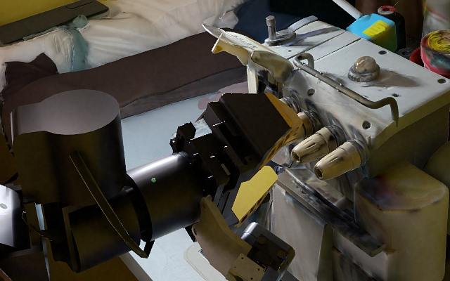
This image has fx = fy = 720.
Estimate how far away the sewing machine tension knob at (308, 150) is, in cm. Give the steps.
True size ~ 3.7 cm
Endpoints: (293, 160), (333, 136)
Size in pixels = sqrt((333 - 293)**2 + (160 - 136)**2) = 47 px
Depth = focal length * true size / size in pixels = 720 * 3.7 / 47 = 56.7 cm
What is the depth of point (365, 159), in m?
0.576
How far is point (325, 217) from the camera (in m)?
0.621
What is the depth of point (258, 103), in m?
0.547
